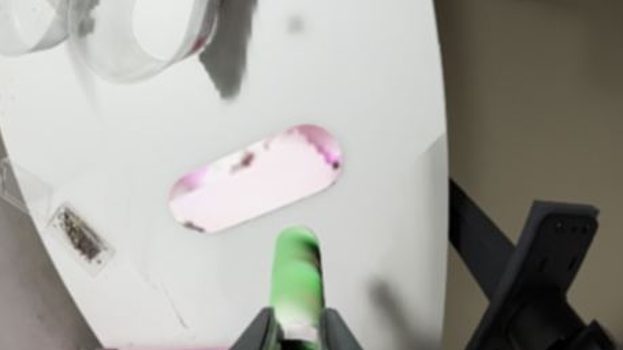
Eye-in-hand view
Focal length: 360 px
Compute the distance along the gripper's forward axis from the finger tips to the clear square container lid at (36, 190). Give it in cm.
15.2cm.

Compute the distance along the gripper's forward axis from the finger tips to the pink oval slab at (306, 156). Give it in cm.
15.2cm.

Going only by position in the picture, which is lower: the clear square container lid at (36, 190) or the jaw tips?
The jaw tips.

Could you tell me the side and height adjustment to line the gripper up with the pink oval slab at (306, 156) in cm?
Right 0.4cm; up 0.0cm.

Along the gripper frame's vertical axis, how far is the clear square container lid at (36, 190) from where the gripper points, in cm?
Down 3.1cm.

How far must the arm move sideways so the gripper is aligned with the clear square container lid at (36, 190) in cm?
Left 22.7cm.

